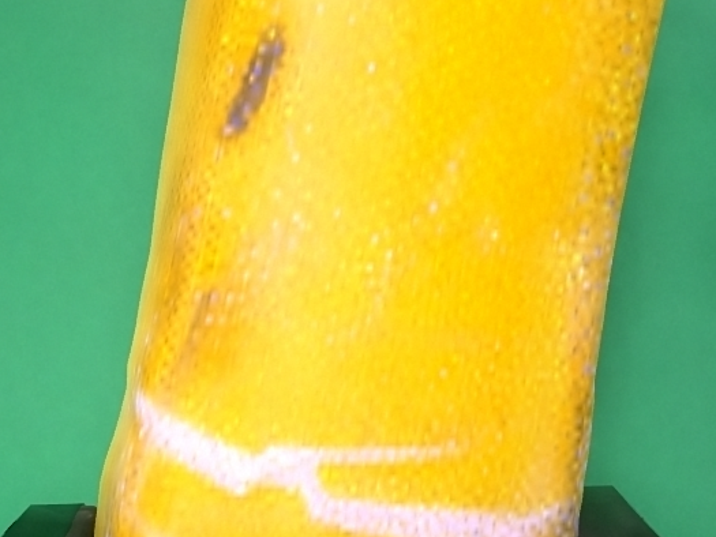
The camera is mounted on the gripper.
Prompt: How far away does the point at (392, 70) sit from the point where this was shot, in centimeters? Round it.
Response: 10

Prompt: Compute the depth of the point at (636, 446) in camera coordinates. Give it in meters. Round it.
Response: 0.17

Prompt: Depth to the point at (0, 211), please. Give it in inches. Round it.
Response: 7

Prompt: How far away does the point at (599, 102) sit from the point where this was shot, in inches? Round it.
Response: 4

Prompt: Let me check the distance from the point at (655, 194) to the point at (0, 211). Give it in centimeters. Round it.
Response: 7

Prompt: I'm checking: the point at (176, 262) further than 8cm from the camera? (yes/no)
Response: yes

